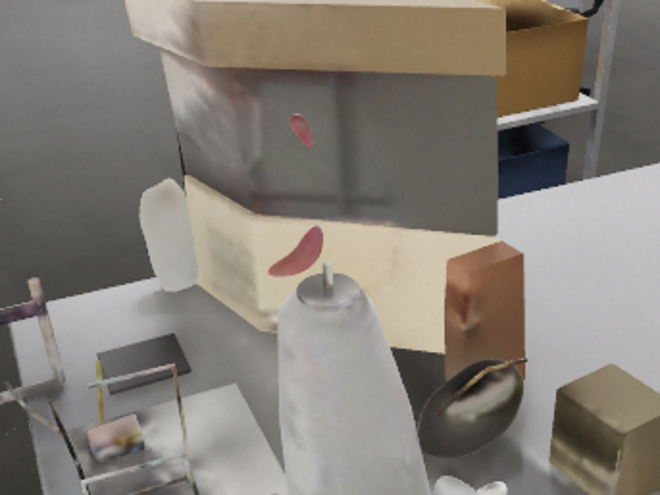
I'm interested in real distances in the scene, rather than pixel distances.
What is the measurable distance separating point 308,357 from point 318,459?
7.2cm

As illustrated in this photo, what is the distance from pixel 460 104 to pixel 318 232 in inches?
5.65

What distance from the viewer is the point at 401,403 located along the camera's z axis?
53.9 cm

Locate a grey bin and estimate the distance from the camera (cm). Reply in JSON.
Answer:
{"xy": [239, 130], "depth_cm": 72.2}

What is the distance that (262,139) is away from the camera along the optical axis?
72.1 cm

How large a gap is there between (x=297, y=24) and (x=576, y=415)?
344 millimetres

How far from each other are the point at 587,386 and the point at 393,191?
218 mm

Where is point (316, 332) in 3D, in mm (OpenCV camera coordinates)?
(-7, 47, 496)

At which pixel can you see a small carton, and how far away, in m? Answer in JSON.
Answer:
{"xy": [607, 434], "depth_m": 0.593}

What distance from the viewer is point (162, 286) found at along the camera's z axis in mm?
883

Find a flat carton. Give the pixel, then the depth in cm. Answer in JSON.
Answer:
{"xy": [358, 8], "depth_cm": 63.5}

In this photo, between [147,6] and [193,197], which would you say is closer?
[147,6]

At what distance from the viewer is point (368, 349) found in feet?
1.663

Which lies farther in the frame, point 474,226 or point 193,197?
point 193,197

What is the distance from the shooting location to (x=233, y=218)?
0.787 metres

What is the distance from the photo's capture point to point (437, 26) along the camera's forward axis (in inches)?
24.94

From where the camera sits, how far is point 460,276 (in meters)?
0.674

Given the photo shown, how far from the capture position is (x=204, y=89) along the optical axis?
0.738m

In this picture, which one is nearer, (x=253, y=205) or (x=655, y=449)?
(x=655, y=449)

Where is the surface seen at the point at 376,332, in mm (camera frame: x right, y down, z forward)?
(27, 49, 512)
